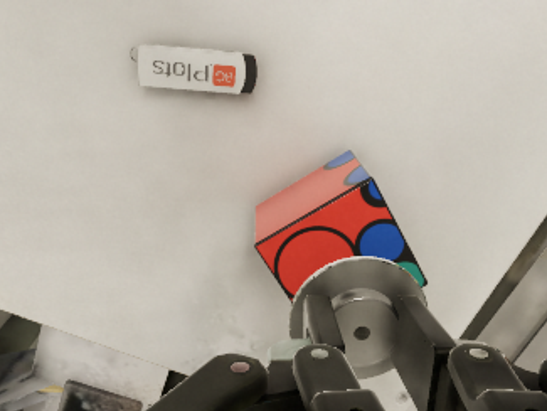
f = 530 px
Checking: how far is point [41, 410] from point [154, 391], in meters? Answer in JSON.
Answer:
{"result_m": 0.198}
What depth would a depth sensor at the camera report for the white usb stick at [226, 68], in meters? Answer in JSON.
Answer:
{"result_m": 0.252}
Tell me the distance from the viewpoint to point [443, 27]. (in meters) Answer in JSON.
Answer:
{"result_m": 0.260}
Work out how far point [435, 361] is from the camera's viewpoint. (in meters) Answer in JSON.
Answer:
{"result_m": 0.127}
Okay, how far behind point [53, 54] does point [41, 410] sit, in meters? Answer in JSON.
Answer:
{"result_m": 0.576}
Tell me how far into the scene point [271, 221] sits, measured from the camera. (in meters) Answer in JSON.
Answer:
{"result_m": 0.241}
